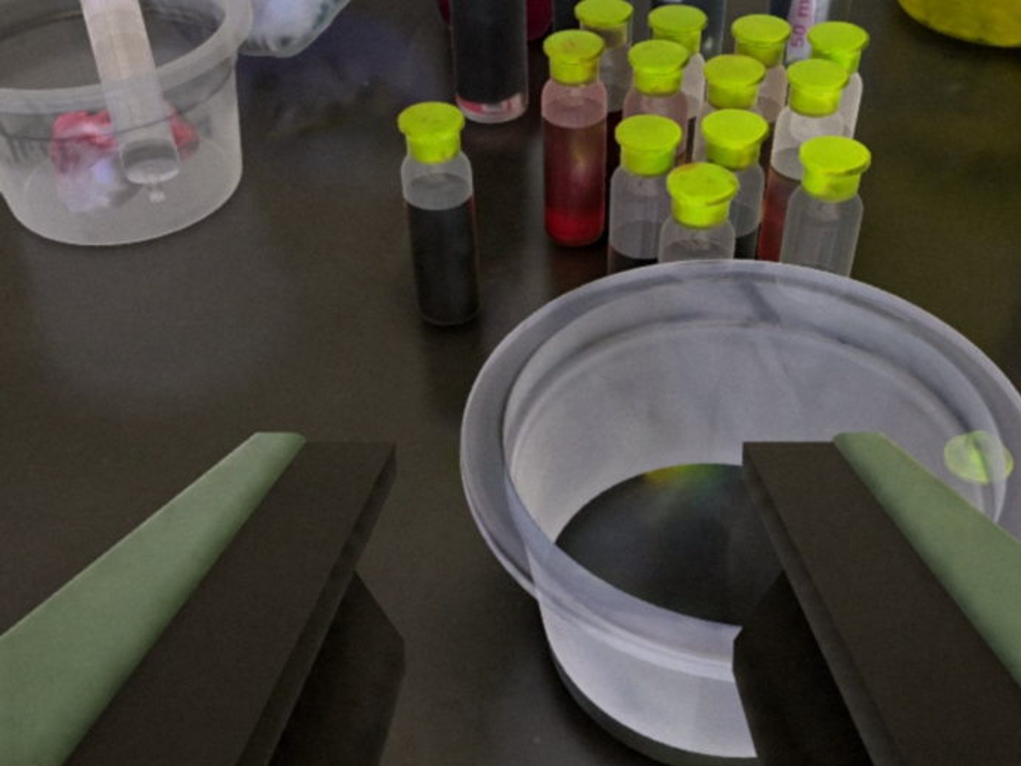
| the dark liquid vial at (452,244) measured width | 1.7 cm |
| depth at the red liquid vial at (583,120) | 31.9 cm |
| estimated width of the red liquid vial at (583,120) | 1.8 cm |
